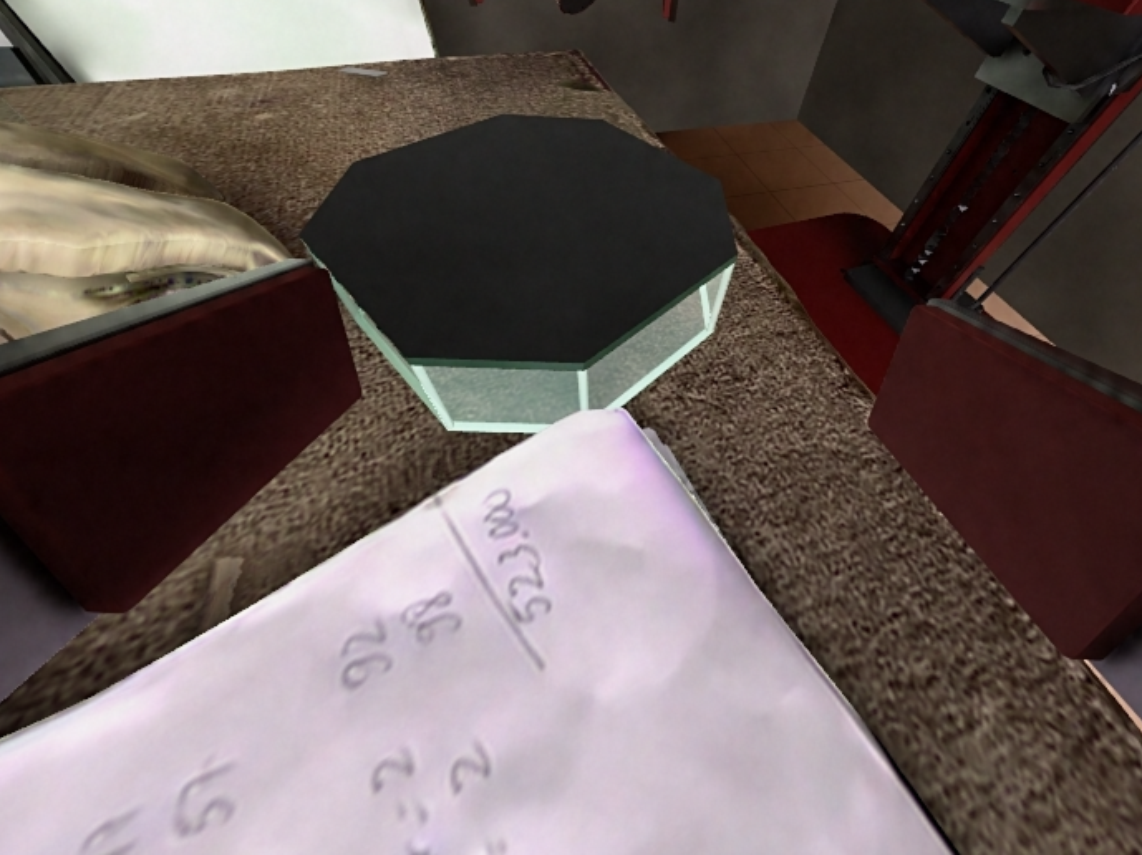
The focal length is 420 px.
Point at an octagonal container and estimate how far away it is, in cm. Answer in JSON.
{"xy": [469, 251], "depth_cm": 14.0}
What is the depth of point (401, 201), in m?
0.15
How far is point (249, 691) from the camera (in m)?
0.09
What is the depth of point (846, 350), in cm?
71.8
